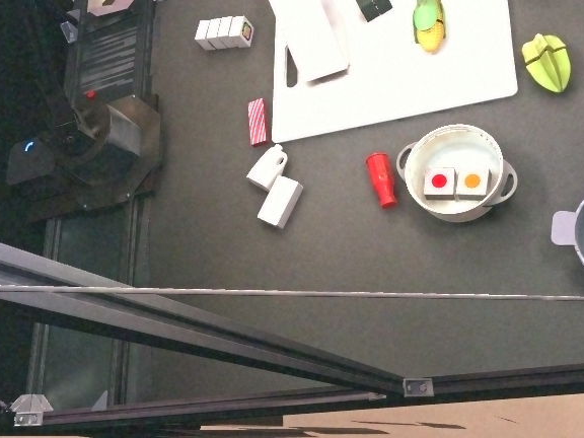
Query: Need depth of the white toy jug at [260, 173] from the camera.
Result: 86.3cm.
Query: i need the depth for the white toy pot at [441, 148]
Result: 76.5cm.
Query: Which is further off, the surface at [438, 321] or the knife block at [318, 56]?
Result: The knife block at [318, 56].
